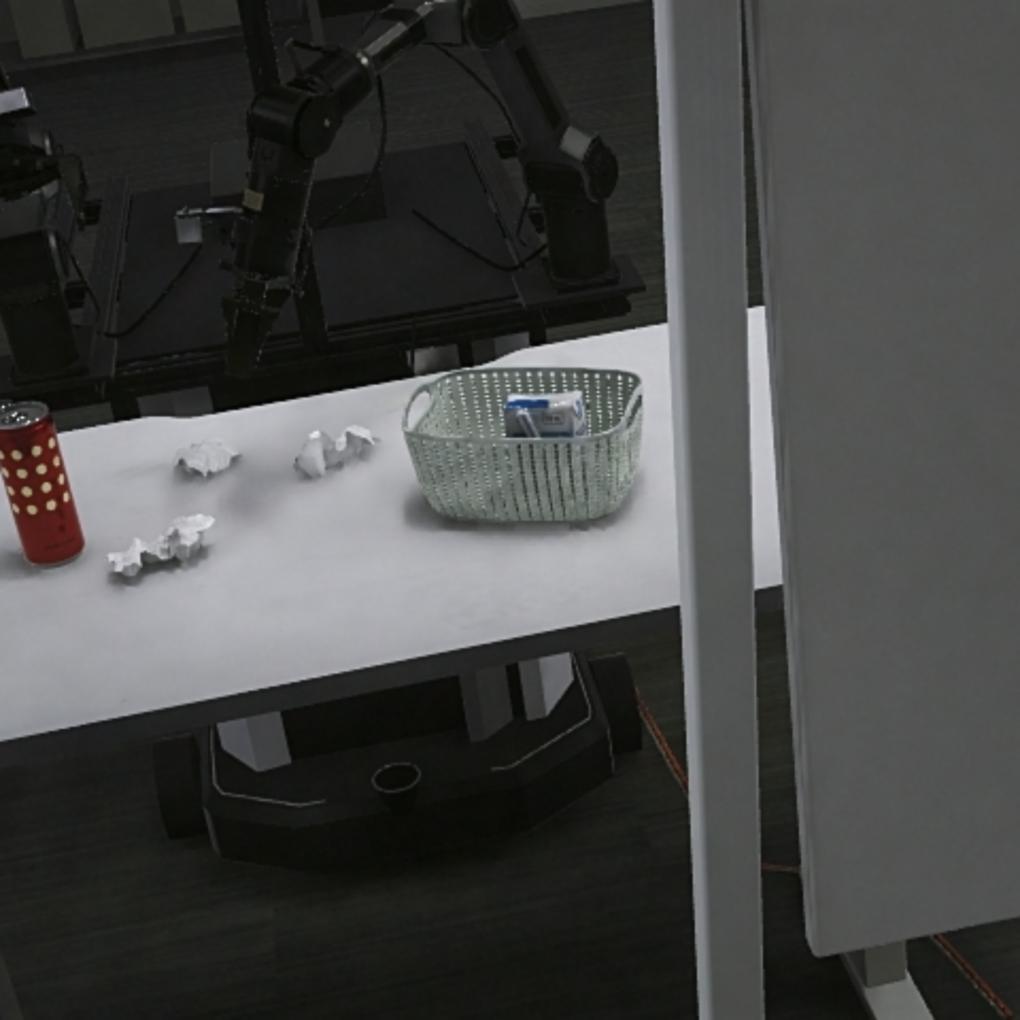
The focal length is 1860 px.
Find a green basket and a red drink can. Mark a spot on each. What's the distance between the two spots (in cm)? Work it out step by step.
Green basket: at (470, 472), depth ~ 167.8 cm
Red drink can: at (43, 464), depth ~ 168.4 cm
Gap in the image plane ~ 38.7 cm
Depth gap = 168.4 - 167.8 = 0.6 cm
Total distance = sqrt(gap in the image plane**2 + depth gap**2) = sqrt(38.7**2 + 0.6**2) = 38.7 cm
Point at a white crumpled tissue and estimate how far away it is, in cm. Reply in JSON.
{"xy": [188, 457], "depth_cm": 187.1}
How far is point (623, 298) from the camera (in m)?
2.16
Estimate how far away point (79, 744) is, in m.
1.50
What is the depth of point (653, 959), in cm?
226.6
